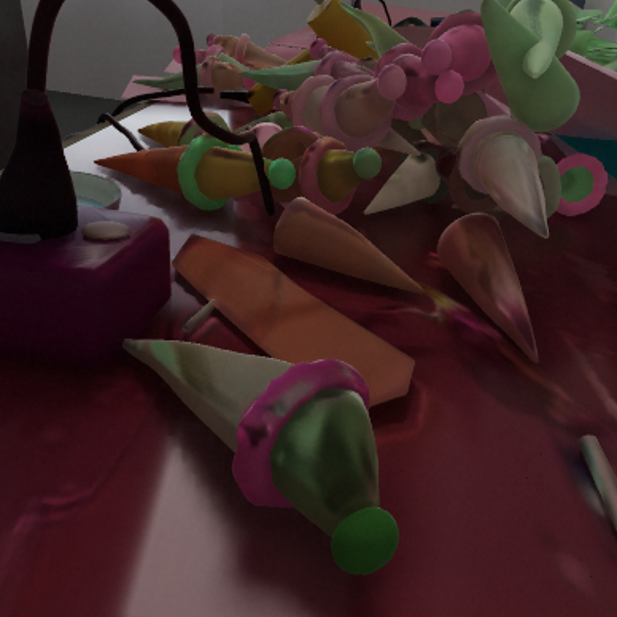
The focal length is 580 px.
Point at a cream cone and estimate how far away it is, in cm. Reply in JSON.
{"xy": [322, 441], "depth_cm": 12.6}
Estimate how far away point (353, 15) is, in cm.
37.4
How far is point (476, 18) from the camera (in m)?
0.281
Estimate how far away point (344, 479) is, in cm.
12.3
